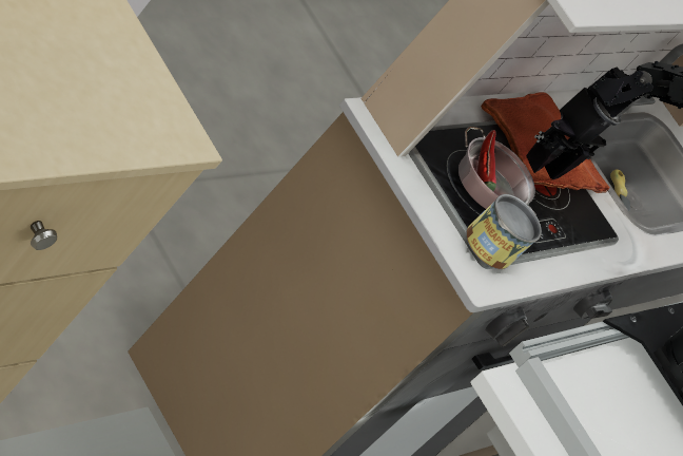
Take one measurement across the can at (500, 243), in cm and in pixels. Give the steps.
Real size ≈ 6.2 cm
Endpoints: (476, 218), (515, 259)
Size in the image = √((515 − 476)² + (259 − 218)²) = 57 px
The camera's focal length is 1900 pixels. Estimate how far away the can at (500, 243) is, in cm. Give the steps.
Depth = focal length × real size ÷ size in the image = 1900 × 6.2 ÷ 57 = 206.7 cm
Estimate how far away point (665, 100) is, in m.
2.102
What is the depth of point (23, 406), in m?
2.285
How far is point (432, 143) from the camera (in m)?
2.185
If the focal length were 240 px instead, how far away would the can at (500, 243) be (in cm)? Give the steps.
Depth = focal length × real size ÷ size in the image = 240 × 6.2 ÷ 57 = 26.1 cm
